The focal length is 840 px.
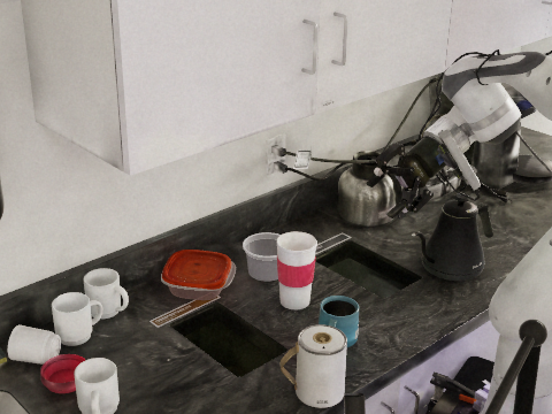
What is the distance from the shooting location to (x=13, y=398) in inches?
63.74

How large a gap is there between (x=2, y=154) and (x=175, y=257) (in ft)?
1.686

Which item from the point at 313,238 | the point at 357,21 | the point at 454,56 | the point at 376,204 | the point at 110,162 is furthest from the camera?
the point at 376,204

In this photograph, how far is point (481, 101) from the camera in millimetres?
1644

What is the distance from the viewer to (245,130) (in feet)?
5.248

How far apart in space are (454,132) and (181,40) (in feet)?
2.044

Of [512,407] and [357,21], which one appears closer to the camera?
[512,407]

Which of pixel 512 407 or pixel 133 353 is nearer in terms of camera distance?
pixel 512 407

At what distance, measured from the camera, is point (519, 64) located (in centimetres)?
150.4

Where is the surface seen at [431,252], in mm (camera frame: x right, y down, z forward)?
(374, 109, 2028)

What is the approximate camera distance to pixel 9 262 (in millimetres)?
1740

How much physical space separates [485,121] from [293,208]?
2.414 feet

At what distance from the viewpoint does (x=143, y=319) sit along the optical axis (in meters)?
1.854

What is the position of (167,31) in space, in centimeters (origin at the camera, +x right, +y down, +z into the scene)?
(-18.2, -29.3, 139.4)

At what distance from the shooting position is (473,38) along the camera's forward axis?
201.7 cm

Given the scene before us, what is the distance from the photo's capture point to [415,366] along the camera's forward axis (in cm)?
177.8

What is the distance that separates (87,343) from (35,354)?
0.434ft

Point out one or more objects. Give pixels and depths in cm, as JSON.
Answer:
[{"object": "black kettle", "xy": [453, 250], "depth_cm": 199.3}, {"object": "white mug", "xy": [75, 304], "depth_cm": 179.3}]
